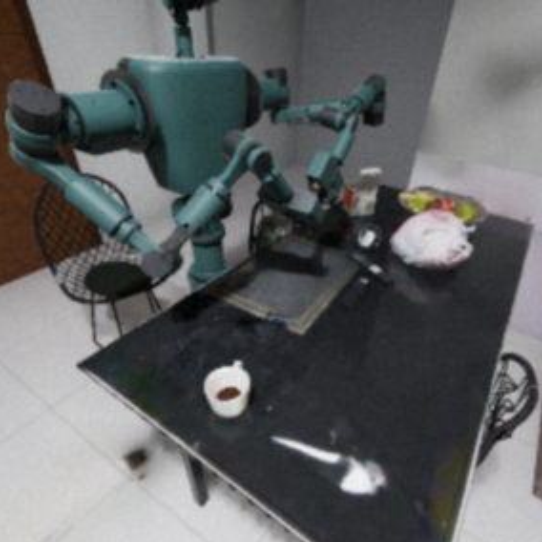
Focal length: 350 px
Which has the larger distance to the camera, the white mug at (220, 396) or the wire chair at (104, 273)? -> wire chair
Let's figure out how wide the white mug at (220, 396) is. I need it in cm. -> 9.1
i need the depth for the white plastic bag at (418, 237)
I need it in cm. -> 114.6
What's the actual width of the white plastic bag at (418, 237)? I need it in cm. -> 24.4
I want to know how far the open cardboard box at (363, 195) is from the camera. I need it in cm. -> 146.4
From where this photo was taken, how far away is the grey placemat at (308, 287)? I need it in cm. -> 106.6
